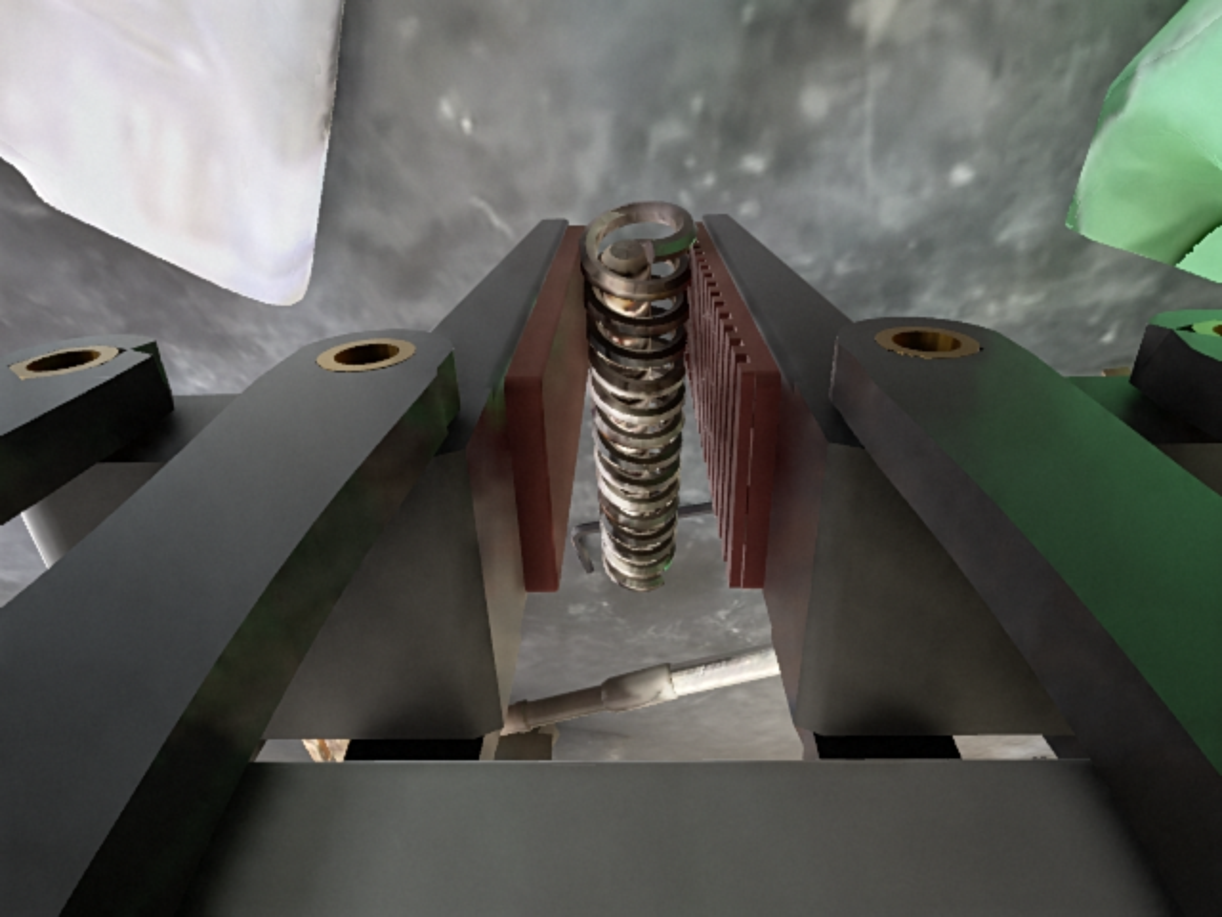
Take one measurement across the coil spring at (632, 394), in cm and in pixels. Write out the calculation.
True size ≈ 1.6 cm
Edge pixels: (590, 392), (685, 398)
Size in pixels = √((685 - 590)² + (398 - 392)²) = 95 px
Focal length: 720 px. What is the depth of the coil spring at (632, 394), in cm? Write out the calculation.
Distance from the camera = focal length × true size / size in pixels = 720 × 1.6 / 95 = 12.1 cm
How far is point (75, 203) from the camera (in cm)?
12.2
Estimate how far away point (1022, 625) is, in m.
0.03
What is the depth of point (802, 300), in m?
0.07
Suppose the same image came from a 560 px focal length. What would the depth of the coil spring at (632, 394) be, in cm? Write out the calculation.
Distance from the camera = focal length × true size / size in pixels = 560 × 1.6 / 95 = 9.4 cm
